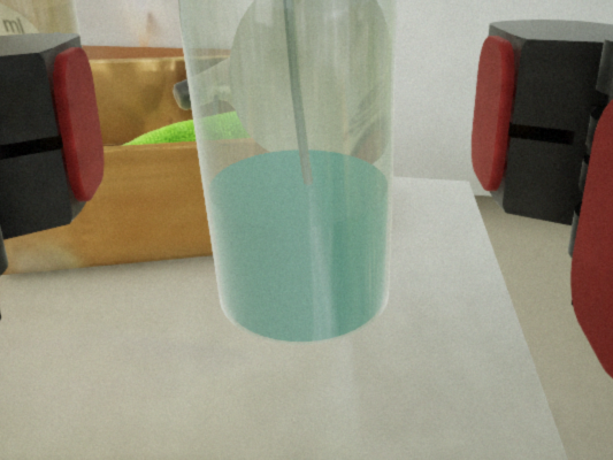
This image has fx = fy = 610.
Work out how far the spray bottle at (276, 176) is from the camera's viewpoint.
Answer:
Somewhere near 16.4 cm.
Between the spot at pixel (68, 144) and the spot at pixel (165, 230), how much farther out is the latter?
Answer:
19.3 cm more distance.
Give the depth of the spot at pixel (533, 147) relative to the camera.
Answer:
Looks like 13.0 cm.
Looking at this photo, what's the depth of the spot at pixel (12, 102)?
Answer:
It's roughly 12.1 cm from the lens.
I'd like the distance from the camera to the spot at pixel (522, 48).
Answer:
Roughly 12.5 cm.
